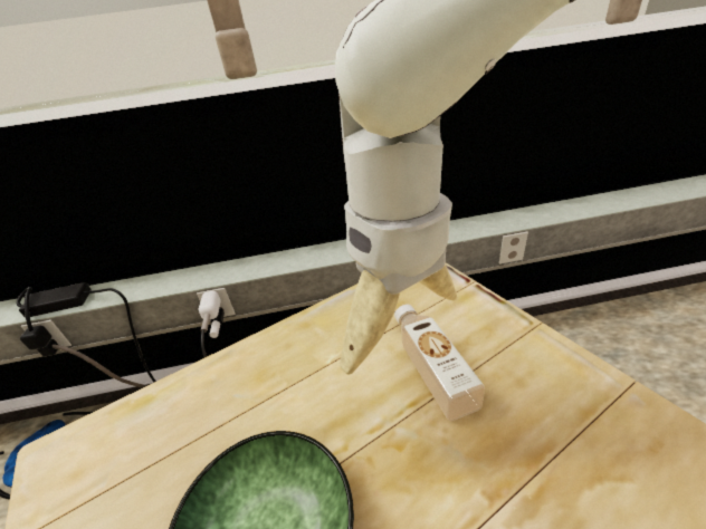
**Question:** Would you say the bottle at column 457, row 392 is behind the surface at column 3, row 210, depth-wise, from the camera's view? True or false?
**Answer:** False.

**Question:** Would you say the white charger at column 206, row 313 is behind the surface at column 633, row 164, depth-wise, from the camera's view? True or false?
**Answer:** False.

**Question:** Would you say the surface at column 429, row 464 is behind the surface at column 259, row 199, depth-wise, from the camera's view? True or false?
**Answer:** False.

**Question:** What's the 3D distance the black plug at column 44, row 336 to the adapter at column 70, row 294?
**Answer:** Close to 11.0 centimeters.

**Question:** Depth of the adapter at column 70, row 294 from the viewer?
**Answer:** It's roughly 86.9 centimeters from the lens.

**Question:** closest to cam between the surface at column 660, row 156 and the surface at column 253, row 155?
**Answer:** The nearer one is the surface at column 253, row 155.

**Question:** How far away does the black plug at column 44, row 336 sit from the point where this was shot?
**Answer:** It's about 84.8 centimeters away.

